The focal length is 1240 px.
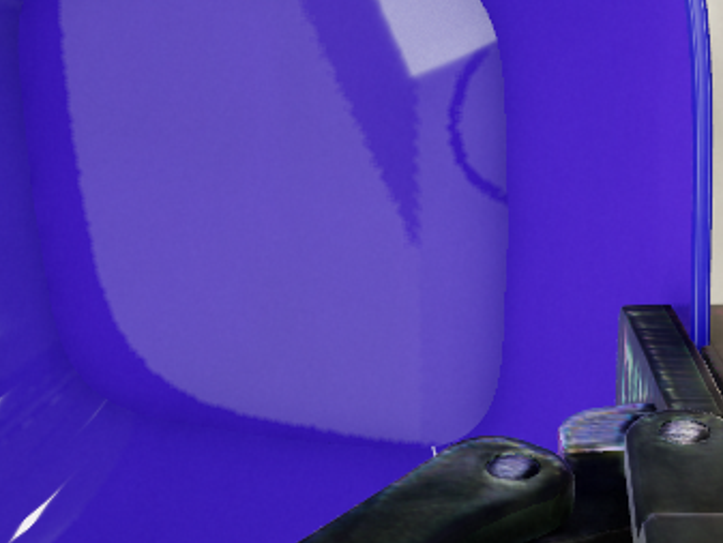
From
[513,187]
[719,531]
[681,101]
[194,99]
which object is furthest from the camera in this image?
[194,99]

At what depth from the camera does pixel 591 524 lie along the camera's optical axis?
11.9cm

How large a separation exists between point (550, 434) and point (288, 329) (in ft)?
0.213

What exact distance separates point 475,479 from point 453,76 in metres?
0.132

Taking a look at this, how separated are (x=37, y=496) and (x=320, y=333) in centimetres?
7.4

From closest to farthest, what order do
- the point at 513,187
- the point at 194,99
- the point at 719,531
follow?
1. the point at 719,531
2. the point at 513,187
3. the point at 194,99

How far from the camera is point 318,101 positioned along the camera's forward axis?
9.72 inches

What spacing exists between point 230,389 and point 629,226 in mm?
120

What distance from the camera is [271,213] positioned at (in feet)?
0.849

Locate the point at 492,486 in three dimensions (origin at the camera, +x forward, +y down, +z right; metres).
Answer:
(0.116, 0.020, 0.012)

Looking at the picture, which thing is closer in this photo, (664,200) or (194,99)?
(664,200)

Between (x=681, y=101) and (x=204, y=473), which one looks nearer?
(x=681, y=101)

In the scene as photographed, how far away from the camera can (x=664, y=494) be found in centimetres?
11.2

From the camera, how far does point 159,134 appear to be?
26.2 cm

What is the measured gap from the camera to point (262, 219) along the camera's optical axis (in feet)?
0.853

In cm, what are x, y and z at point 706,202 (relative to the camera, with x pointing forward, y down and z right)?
(14.5, -0.8, 4.1)

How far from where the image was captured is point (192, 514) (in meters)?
0.271

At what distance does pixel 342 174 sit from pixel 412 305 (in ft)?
0.100

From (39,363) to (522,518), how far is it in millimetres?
194

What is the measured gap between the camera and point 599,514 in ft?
0.395

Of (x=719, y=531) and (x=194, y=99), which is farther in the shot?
(x=194, y=99)

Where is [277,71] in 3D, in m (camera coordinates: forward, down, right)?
(0.248, -0.039, -0.016)

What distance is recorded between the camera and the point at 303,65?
245 mm
